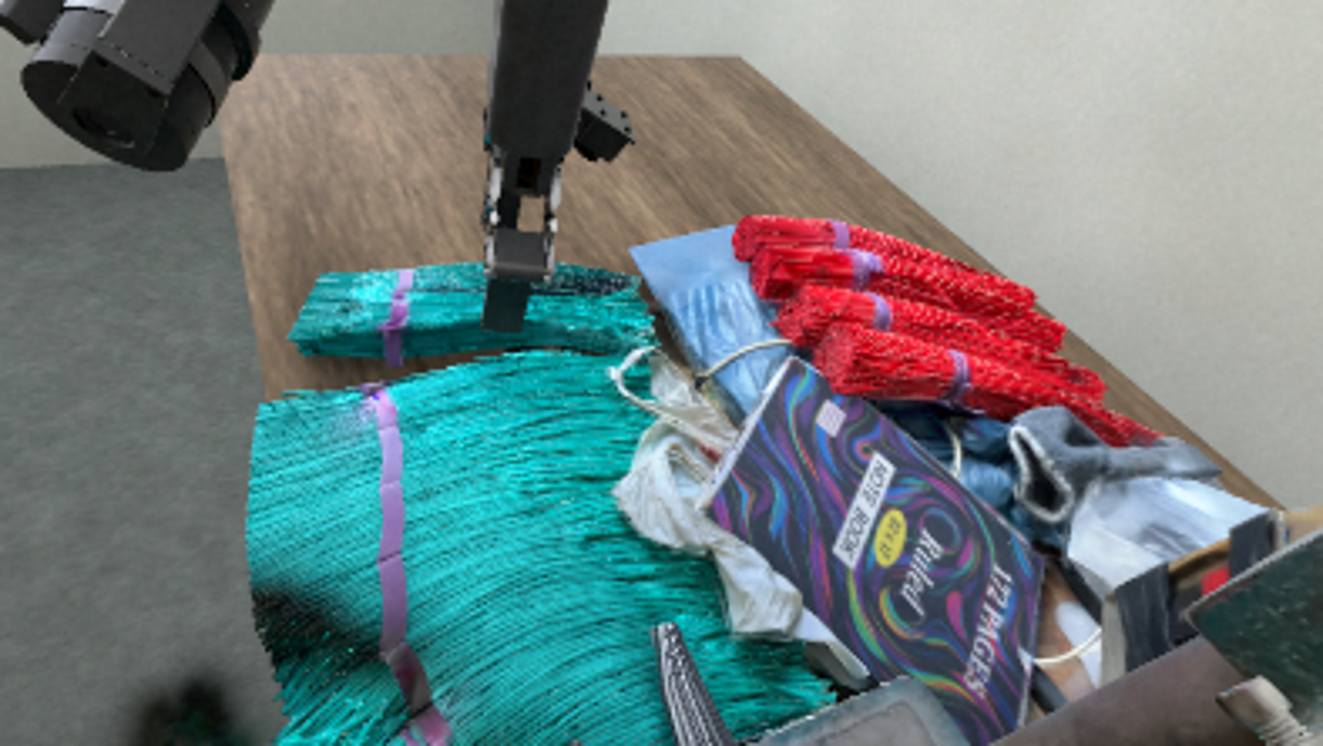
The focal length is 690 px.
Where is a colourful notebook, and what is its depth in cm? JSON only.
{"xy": [931, 623], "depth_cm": 41.4}
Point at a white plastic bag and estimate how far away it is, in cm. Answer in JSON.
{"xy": [700, 445], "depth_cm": 46.6}
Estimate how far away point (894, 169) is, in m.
0.959
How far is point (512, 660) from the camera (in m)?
0.354
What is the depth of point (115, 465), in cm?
120.4
